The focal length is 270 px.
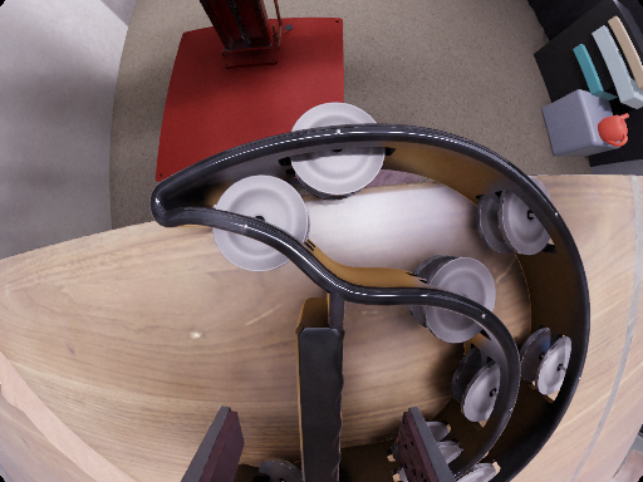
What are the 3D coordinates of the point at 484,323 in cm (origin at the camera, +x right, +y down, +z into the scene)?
(5.8, 2.9, 8.2)

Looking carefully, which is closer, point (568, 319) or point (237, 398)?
point (568, 319)

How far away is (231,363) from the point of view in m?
0.132

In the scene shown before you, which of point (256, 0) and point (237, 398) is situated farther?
point (256, 0)

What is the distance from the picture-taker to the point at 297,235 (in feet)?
0.323

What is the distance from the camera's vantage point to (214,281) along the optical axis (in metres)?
0.130

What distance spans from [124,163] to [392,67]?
48.97 inches

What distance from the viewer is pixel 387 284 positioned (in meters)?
0.088

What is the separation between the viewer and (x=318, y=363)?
0.284 feet

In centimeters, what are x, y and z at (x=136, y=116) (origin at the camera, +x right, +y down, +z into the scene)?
(-85.4, -57.6, 97.0)

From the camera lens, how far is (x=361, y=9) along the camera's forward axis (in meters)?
0.945

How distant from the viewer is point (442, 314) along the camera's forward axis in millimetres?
99

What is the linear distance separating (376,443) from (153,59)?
5.108 ft

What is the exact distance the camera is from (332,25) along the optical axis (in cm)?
68.9

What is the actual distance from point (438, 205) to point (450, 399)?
113 millimetres

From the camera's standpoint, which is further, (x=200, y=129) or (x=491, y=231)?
(x=200, y=129)

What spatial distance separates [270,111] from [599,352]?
829 mm

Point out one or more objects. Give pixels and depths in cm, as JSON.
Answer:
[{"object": "tan wrap", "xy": [123, 477], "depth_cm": 13.9}]
